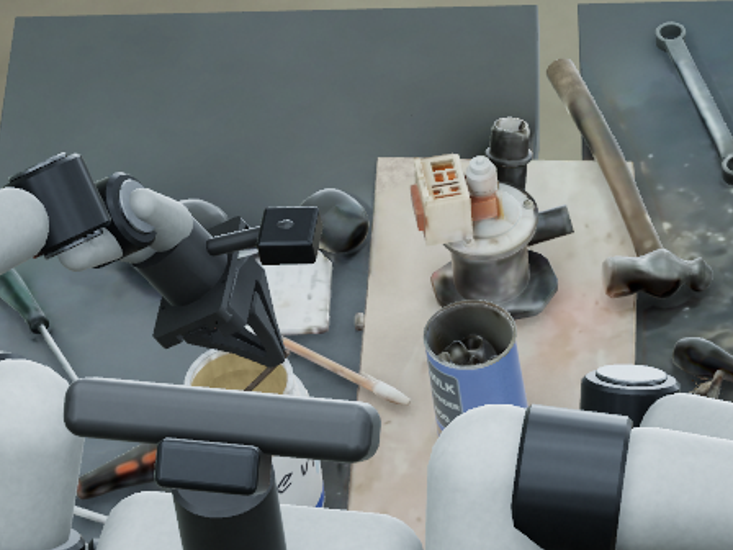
Q1. The spot at pixel 231,27: more than 2.5 meters from the lens or not?
A1. Yes

Q2. Assess if the spot at pixel 287,437 is at a larger distance from the camera than the slim orange-brown stick near 305,352.
A2. No

Q3. Of the spot at pixel 593,437 and the big ring wrench near 702,100, is the latter farther from the camera?
A3. Yes

Q4. Guess how far the hammer near 620,272 is from the lens. (in m) Tell me briefly.
A4. About 3.01 meters from the camera.

